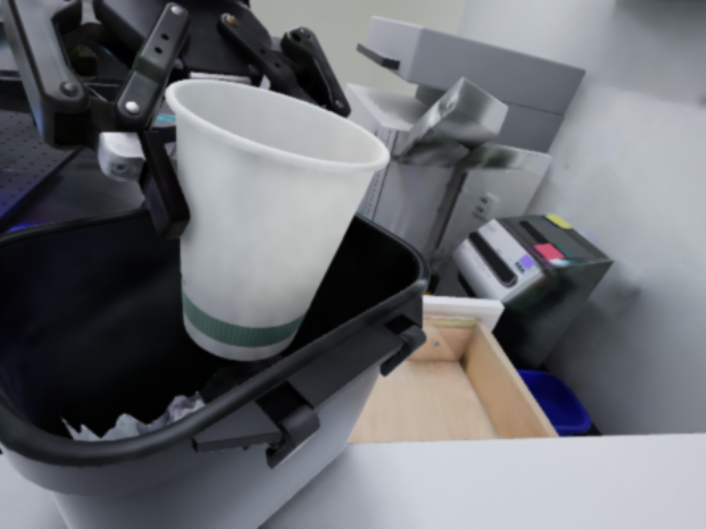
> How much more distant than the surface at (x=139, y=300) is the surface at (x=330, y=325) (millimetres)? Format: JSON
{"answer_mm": 70}
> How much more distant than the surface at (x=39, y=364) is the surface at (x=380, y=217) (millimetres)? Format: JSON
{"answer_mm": 1446}
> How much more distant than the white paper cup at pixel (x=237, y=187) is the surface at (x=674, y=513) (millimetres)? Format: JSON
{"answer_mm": 182}
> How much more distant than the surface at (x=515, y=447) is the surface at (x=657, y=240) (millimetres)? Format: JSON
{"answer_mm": 889}
